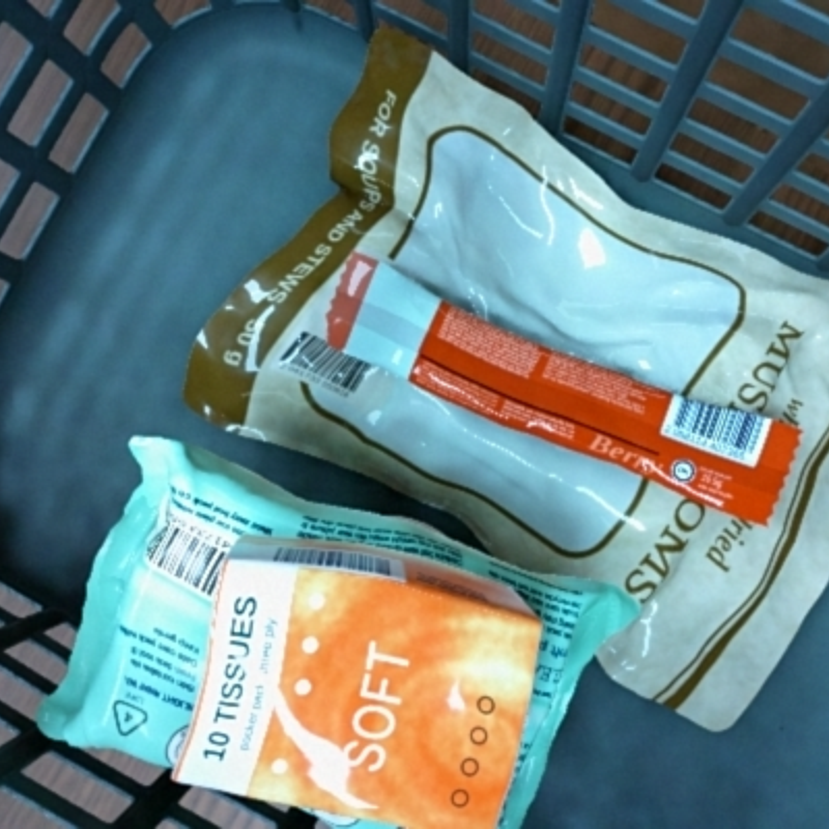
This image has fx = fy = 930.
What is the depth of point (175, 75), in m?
0.340
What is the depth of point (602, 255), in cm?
32.5
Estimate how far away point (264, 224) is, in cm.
33.9
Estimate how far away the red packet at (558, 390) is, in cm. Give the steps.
Actual size ≈ 15.7 cm
Edge pixels: (331, 299), (785, 481)
Apparent size = √((785 - 331)² + (481 - 299)²) = 489 px
Depth = focal length × actual size / apparent size = 930 × 15.7 / 489 = 29.9 cm
